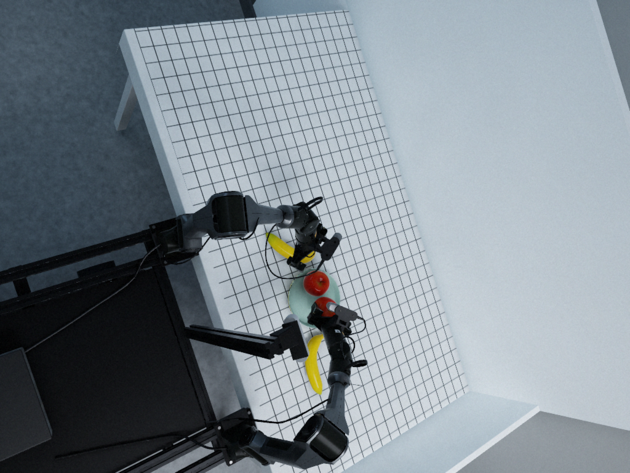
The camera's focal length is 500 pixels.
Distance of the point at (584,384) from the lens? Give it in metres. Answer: 1.42m
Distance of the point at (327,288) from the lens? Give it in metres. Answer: 1.54m
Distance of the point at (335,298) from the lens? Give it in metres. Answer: 1.62m
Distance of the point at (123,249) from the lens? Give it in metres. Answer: 2.06m
